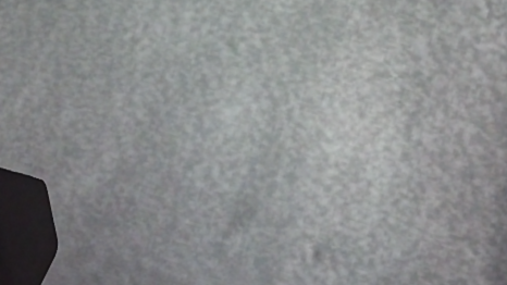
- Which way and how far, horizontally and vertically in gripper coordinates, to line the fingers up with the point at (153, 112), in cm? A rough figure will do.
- 5 cm to the left; 5 cm down
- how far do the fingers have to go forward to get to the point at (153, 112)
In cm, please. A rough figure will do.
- around 10 cm
